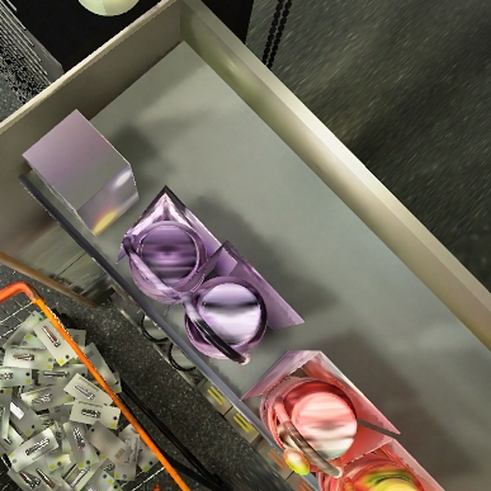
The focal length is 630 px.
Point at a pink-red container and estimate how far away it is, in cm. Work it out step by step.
Pixel: (325, 400)
Opposite edges: (283, 450), (352, 383)
Span in the image = √((352 - 283)² + (450 - 383)²) = 96 px
Real span ≈ 9.2 cm
Distance = focal length · real span / span in the image = 630 · 9.2 / 96 = 60.4 cm
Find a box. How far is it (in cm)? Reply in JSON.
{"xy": [62, 159], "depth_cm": 61.6}
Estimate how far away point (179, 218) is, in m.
0.68
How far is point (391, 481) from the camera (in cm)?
57.0
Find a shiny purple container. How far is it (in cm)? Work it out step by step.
Pixel: (159, 268)
Opposite edges: (135, 282), (199, 219)
Span in the image = √((199 - 135)² + (282 - 219)²) = 90 px
Real span ≈ 8.9 cm
Distance = focal length · real span / span in the image = 630 · 8.9 / 90 = 62.3 cm
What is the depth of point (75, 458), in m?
1.58
